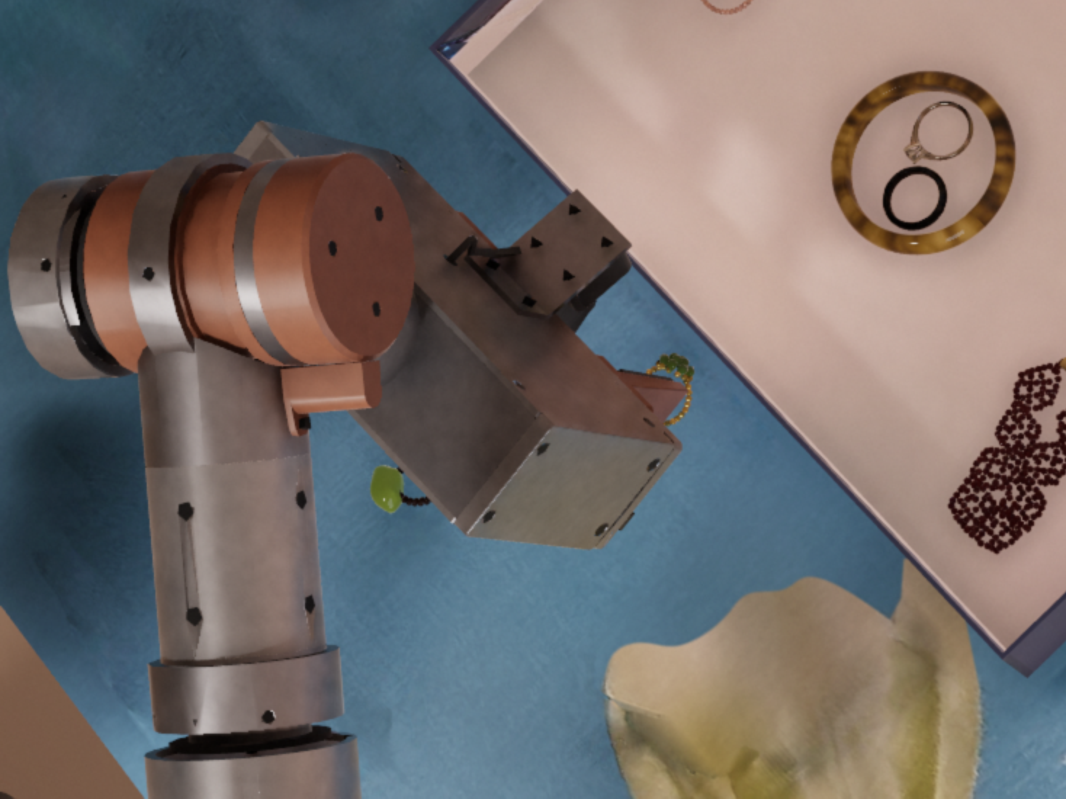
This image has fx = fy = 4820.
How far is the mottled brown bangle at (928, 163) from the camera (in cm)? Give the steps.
Real size ≈ 6.4 cm
Opposite edges: (830, 163), (1015, 163)
Apparent size = 1015 - 830 = 185 px
Depth = focal length × real size / apparent size = 4820 × 6.4 / 185 = 166.7 cm
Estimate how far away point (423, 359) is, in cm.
144.1
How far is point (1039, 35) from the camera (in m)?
1.623
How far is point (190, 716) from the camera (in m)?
1.291
